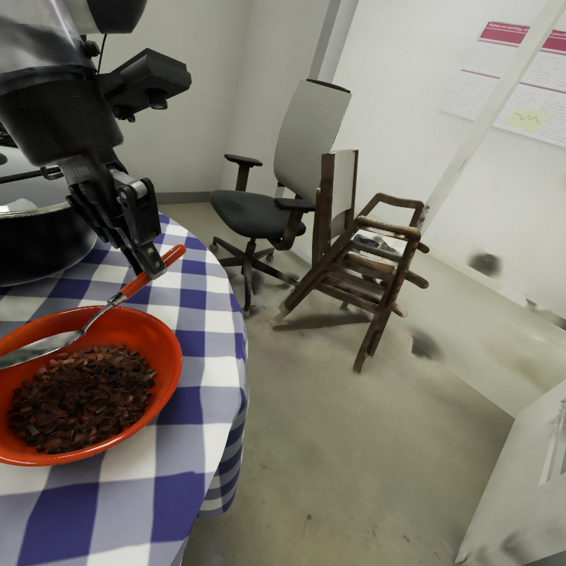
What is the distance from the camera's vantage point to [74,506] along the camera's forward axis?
230 mm

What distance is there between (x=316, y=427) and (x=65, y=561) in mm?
1056

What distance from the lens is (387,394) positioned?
138.7cm

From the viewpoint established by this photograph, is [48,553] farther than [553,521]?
No

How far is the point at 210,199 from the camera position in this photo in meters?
1.469

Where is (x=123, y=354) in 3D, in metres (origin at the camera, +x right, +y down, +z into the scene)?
(-0.182, 0.079, 0.325)

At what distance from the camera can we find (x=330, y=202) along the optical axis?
45.73 inches

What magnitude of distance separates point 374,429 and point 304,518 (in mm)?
465

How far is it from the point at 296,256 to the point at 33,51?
6.637 feet

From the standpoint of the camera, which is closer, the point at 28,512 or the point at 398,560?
the point at 28,512

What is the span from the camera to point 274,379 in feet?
4.156

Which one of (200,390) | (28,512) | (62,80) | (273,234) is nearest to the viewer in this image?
(62,80)

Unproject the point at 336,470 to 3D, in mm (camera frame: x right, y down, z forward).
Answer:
(200, 673, 1040)

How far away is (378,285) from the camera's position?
3.882ft

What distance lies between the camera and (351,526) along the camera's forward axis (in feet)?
3.011

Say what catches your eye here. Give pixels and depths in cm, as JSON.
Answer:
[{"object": "spoon", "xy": [53, 344], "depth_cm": 25.3}, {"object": "brown chunks", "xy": [122, 404], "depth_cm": 28.7}, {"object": "wooden armchair", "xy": [334, 173], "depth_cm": 123.9}, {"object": "office chair", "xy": [238, 208], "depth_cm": 139.9}]

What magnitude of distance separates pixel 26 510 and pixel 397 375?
5.113 feet

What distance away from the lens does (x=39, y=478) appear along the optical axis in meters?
0.237
